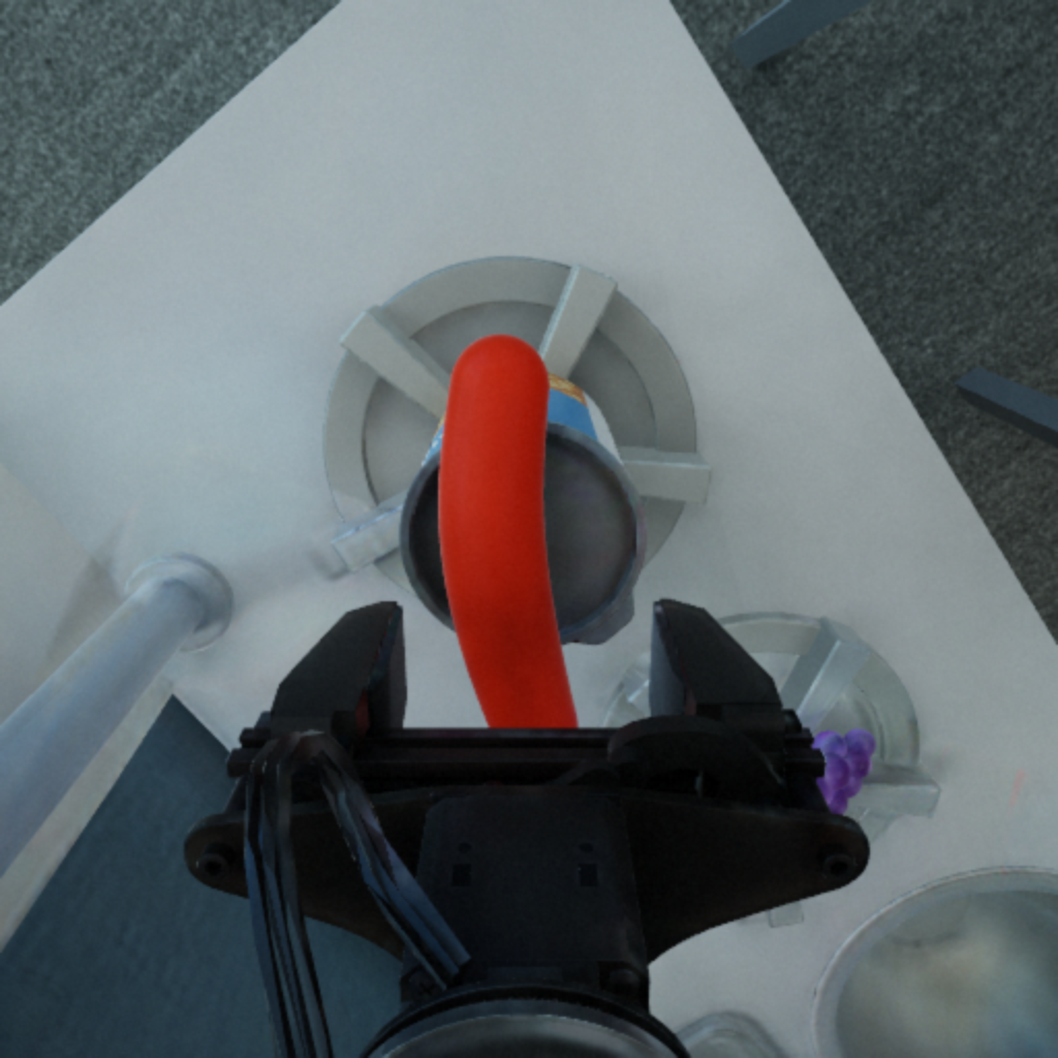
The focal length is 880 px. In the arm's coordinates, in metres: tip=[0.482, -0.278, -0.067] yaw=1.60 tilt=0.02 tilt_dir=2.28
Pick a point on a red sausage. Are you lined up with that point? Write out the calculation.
Red sausage: at (503, 457)
Spot straight below the gripper: (526, 616)
Error right in the picture ≈ -0.005 m
Error up in the picture ≈ 0.037 m
Picture right, in the arm's axes = (cos(yaw), sin(yaw)) = (cos(1.60), sin(1.60)) = (-0.029, 1.000)
Picture up, in the arm's axes = (-sin(yaw), cos(yaw)) = (-1.000, -0.029)
Move = error right × picture right + error up × picture up = -0.005 × (-0.029, 1.000) + 0.037 × (-1.000, -0.029) = (-0.037, -0.006) m
Goal = tip + move = (0.482, -0.278) + (-0.037, -0.006) = (0.445, -0.284) m
Distance to move = √((-0.037)² + (-0.006)²) = 0.037 m
Lined up (within 0.02 m)? 0.037 ≥ 0.02, so no
